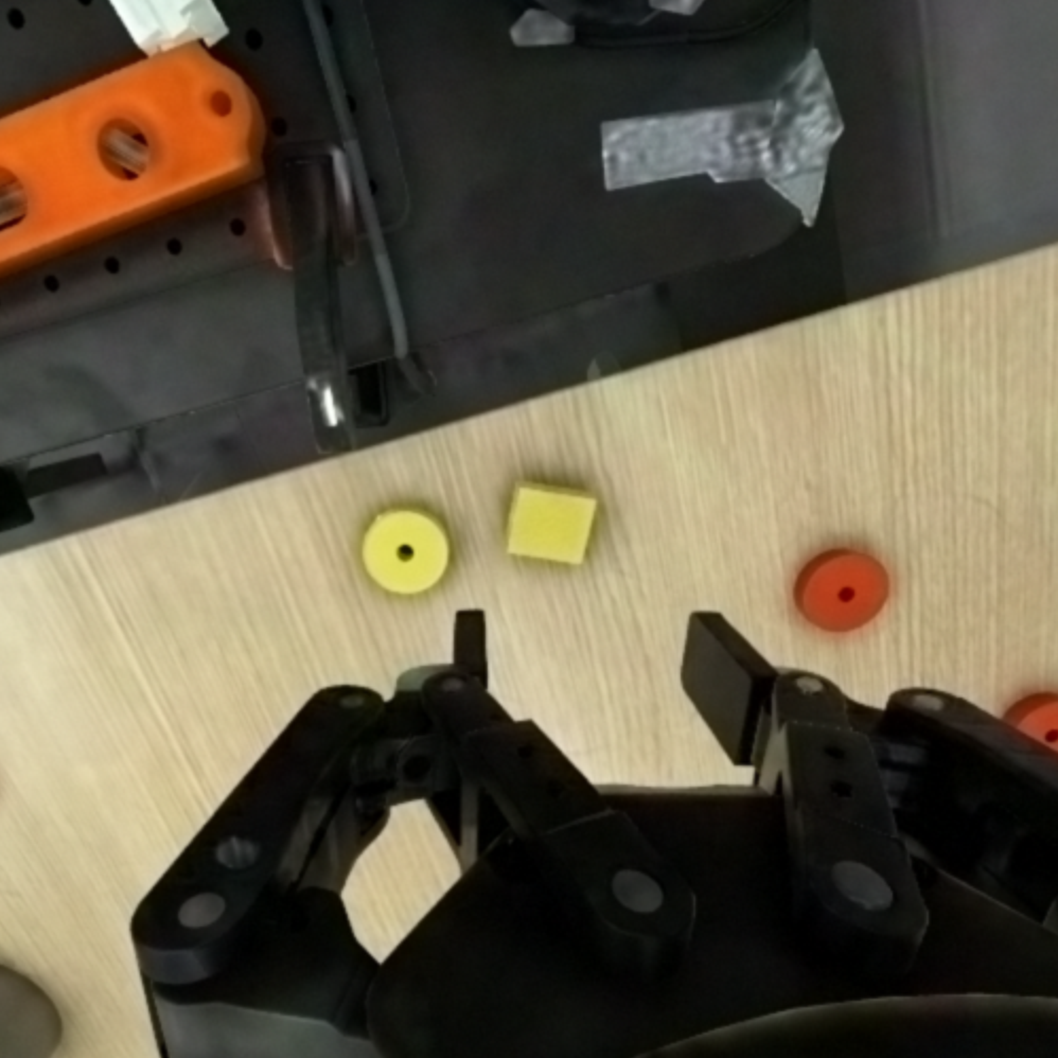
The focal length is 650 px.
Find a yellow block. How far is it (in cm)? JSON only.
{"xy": [550, 533], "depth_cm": 26.4}
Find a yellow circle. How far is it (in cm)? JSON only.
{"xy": [389, 535], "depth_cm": 27.2}
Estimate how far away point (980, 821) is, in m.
0.10
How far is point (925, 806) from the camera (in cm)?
11.7
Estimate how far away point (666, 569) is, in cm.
28.7
